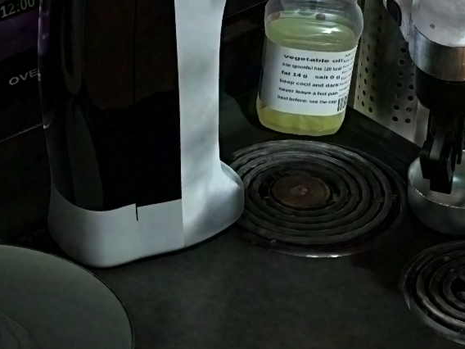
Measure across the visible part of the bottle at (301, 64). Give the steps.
True span ≈ 9.8 cm
Endpoints: (262, 61), (352, 69)
Span in the image = √((352 - 262)² + (69 - 61)²) = 90 px
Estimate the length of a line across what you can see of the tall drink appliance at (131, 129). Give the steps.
True span ≈ 17.0 cm
Endpoints: (45, 135), (218, 124)
Span in the image = √((218 - 45)² + (135 - 124)²) = 173 px
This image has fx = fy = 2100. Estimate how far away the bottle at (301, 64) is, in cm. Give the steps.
Distance from the camera = focal length × true span / span in the image = 2100 × 9.8 / 90 = 228.7 cm
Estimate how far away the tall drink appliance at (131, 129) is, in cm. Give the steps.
Distance from the camera = focal length × true span / span in the image = 2100 × 17.0 / 173 = 206.4 cm
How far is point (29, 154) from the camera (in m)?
2.180
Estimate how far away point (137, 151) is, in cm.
203.3
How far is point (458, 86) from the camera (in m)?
1.955
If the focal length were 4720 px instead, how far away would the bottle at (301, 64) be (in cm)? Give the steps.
Distance from the camera = focal length × true span / span in the image = 4720 × 9.8 / 90 = 514.0 cm
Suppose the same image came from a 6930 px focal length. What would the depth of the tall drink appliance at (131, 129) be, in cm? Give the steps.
Distance from the camera = focal length × true span / span in the image = 6930 × 17.0 / 173 = 681.0 cm
